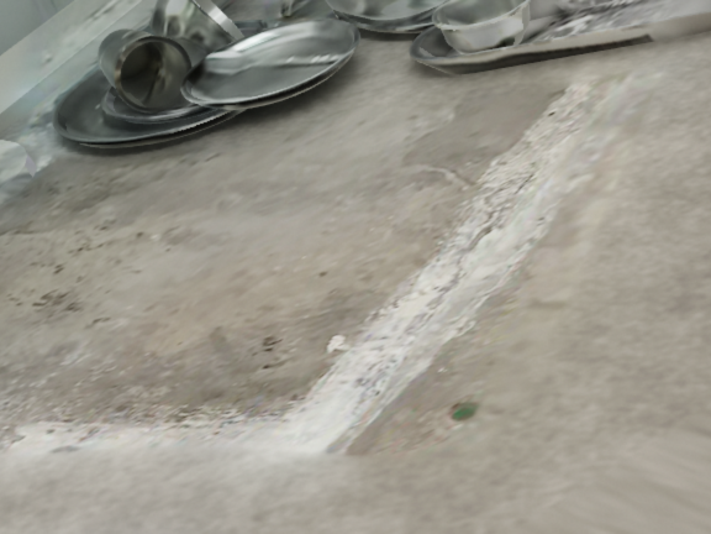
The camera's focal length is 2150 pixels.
The z-distance from the camera to the small steel plate at pixel [236, 63] is 1.93m.
The steel tumbler at pixel [151, 57] has a depth from the camera of 1.99m.
Of the spot at pixel [435, 162] and the spot at pixel [383, 389], the one nearer the lens is the spot at pixel [383, 389].
